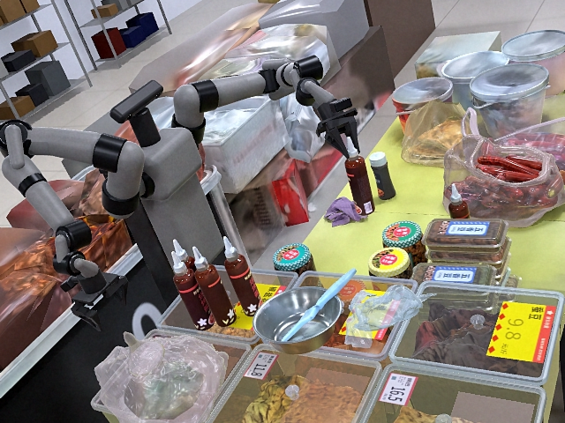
What's the z-distance of the sauce bottle at pixel x=199, y=315 from the camera?
Approx. 5.0 feet.
Relative to the camera, is the snack tub at pixel x=450, y=240 nearer than the purple cloth at pixel x=340, y=204? True or false?
True.
What's the length of the vector from the purple cloth at pixel x=340, y=204 to the sauce bottle at pixel x=199, y=315?
Approx. 2.6 feet.
Determine whether pixel x=334, y=294 is positioned at a distance of less than 2 feet from the camera. True or false?
False.
What is the distance between the camera and pixel x=395, y=142?
Approx. 8.1 feet.
How far back from the lens is pixel x=423, y=211?
Approx. 6.7 feet.
